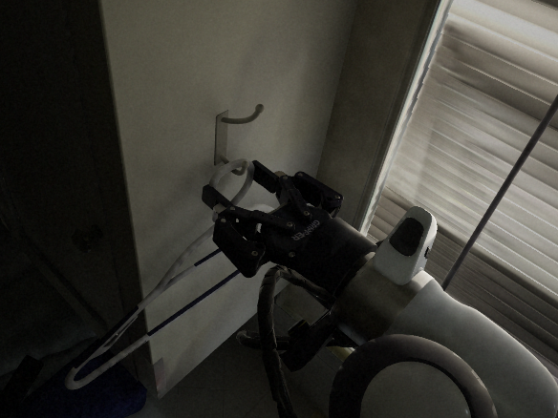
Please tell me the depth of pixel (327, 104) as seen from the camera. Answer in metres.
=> 0.660 m.
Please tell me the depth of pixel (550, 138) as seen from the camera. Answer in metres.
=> 0.508 m.
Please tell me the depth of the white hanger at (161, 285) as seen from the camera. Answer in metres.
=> 0.556 m.
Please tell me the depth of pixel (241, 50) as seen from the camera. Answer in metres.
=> 0.458 m.
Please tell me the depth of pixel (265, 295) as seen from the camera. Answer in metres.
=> 0.326 m.
